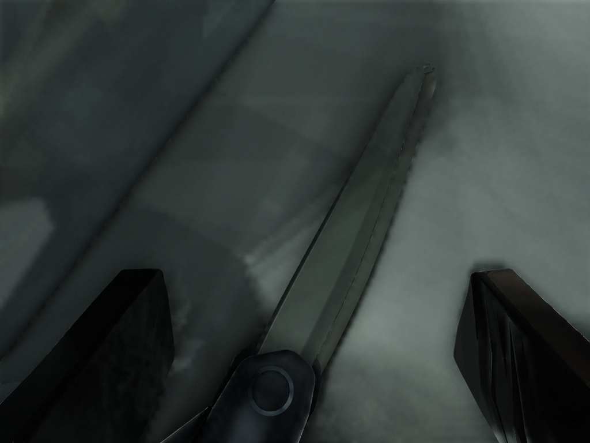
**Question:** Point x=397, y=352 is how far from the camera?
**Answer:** 0.087 meters

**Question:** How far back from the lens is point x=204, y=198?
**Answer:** 0.101 meters

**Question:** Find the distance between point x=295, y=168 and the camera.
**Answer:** 0.103 meters

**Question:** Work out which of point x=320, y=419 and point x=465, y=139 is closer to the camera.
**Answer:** point x=320, y=419

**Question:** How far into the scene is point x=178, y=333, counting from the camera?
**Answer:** 0.089 meters

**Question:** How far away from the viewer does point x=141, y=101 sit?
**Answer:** 0.090 meters

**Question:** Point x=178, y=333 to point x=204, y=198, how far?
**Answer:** 0.034 meters

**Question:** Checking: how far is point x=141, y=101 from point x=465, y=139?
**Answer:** 0.083 meters

